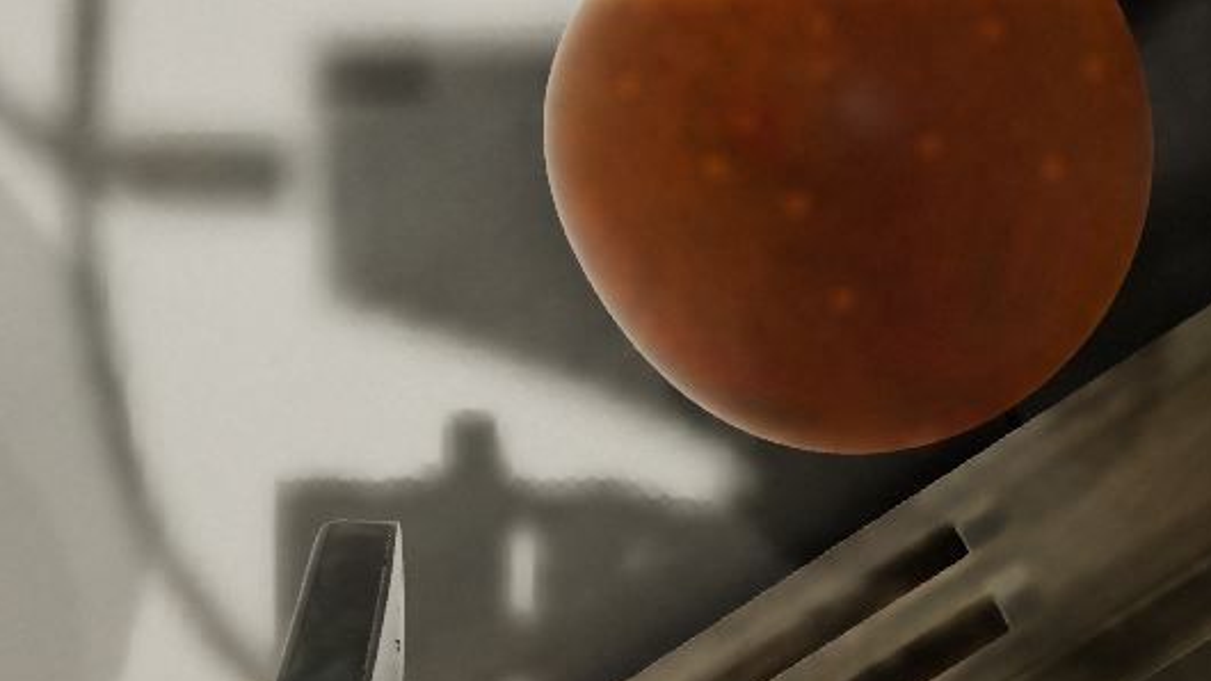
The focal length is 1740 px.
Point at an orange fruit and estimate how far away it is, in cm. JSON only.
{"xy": [860, 149], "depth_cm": 17.3}
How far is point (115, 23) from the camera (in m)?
0.24
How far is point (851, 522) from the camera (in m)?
0.26
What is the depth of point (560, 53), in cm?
20.3
